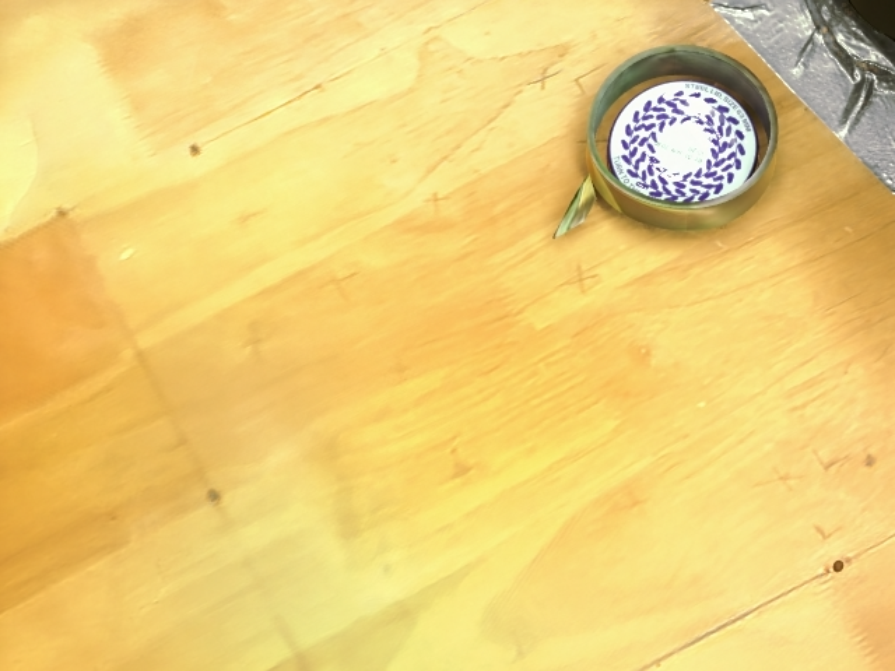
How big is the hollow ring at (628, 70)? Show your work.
True span ≈ 8.2 cm
Opposite edges: (586, 143), (778, 132)
Apparent span = √((778 - 586)² + (143 - 132)²) = 192 px
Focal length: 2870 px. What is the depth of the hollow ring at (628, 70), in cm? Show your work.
Distance from the camera = focal length × true span / apparent span = 2870 × 8.2 / 192 = 122.6 cm
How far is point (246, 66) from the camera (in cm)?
128.2
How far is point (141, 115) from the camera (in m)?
1.278
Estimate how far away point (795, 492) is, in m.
1.187
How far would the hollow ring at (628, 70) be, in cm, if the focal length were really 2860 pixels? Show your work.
Distance from the camera = focal length × true span / apparent span = 2860 × 8.2 / 192 = 122.1 cm
